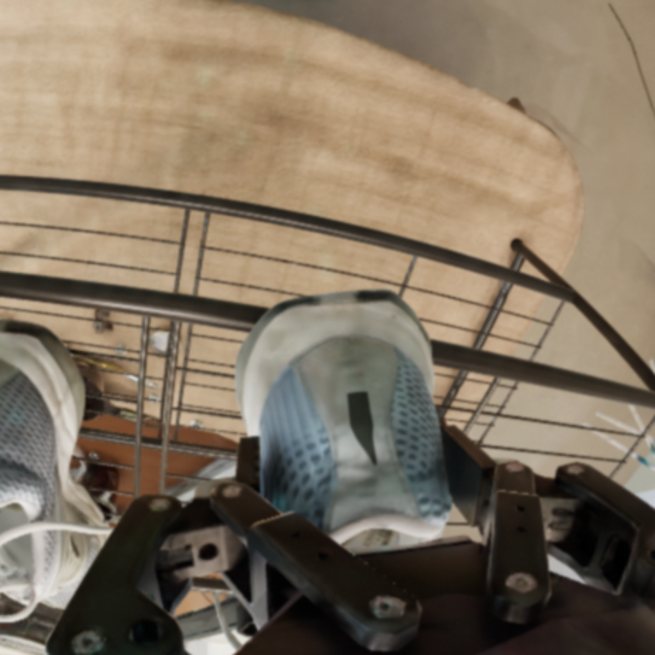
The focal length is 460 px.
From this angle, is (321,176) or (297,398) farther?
(321,176)

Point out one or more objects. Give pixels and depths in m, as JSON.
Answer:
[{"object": "sneaker", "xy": [23, 381], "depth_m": 0.176}, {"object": "black metal shoe rack", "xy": [583, 382], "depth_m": 0.278}]

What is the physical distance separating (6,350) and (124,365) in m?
0.435

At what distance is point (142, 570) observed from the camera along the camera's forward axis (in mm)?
77

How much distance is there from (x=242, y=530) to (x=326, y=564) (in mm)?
25

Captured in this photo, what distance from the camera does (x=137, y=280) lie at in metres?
0.528

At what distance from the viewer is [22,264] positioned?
463 mm

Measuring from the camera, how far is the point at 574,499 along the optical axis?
11.5 cm

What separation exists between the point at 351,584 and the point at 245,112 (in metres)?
0.470

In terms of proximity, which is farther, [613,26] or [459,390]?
[613,26]

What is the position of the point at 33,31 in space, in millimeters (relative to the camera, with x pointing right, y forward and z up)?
(-291, 349, 327)

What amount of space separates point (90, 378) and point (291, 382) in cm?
50.0

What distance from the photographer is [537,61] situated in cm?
112.1

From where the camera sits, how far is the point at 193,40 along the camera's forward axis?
1.296 feet

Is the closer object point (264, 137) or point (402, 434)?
point (402, 434)

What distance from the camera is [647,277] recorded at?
156.2 centimetres

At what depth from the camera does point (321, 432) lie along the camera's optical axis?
13.1 centimetres

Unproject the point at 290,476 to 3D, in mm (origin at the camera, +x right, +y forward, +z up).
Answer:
(-11, 133, -45)
